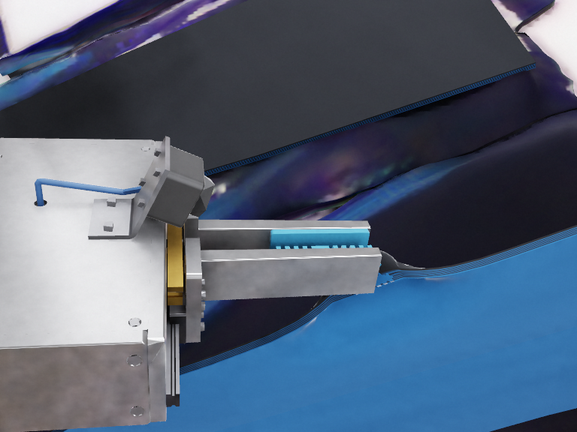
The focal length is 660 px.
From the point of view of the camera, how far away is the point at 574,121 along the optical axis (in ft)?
2.164

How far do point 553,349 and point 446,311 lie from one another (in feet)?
0.365

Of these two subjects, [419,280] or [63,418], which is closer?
[63,418]

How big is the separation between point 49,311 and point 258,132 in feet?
1.533

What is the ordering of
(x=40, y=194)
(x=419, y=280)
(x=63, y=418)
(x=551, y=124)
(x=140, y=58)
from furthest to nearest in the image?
(x=140, y=58)
(x=551, y=124)
(x=419, y=280)
(x=40, y=194)
(x=63, y=418)

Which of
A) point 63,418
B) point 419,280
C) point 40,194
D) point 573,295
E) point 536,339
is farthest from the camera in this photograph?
point 536,339

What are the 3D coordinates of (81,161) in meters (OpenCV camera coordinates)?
(-0.099, -0.026, 0.317)

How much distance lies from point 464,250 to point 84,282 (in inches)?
16.09

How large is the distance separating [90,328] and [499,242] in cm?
43.7

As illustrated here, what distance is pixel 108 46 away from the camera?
0.782 metres

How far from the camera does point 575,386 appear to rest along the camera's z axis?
455 mm

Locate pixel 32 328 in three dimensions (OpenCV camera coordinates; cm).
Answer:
(-8.7, 3.8, 22.6)

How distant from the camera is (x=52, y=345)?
220 mm

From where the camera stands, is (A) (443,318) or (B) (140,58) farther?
(B) (140,58)

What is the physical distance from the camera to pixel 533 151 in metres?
0.630

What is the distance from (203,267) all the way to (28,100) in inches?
21.75

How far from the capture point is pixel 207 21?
775mm

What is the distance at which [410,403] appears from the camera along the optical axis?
1.368ft

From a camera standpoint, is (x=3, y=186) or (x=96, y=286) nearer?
(x=96, y=286)

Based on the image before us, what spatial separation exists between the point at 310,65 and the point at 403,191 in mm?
186

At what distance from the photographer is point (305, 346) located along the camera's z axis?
0.333 metres

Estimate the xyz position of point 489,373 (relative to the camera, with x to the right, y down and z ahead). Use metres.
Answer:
(0.124, 0.098, 0.411)

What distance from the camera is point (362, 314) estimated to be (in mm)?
332
